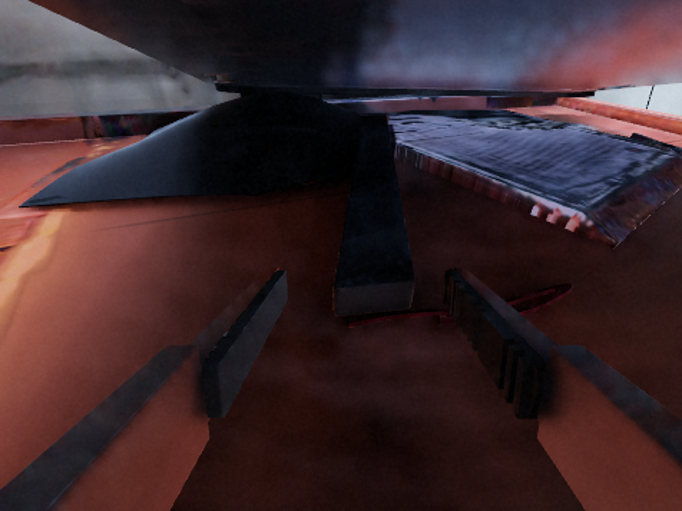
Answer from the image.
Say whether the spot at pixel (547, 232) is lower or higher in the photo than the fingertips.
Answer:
The spot at pixel (547, 232) is higher in the photo.
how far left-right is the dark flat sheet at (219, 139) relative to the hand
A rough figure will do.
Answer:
The left/right displacement of the dark flat sheet at (219, 139) relative to the tool tip is 0.10 meters to the left.
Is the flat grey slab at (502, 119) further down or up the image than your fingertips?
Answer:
In the image, the flat grey slab at (502, 119) appears further up.
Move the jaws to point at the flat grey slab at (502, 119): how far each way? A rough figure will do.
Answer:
The planar move that aligns the end effector with the flat grey slab at (502, 119) is 0.15 meters to the right and 0.09 meters up.
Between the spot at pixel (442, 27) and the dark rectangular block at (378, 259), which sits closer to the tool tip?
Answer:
Out of the spot at pixel (442, 27) and the dark rectangular block, the TCP is closer to the dark rectangular block.
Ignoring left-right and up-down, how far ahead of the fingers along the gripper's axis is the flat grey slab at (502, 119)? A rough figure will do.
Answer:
Along the gripper's pointing direction, the flat grey slab at (502, 119) lies ahead of the fingertips by 0.24 meters.
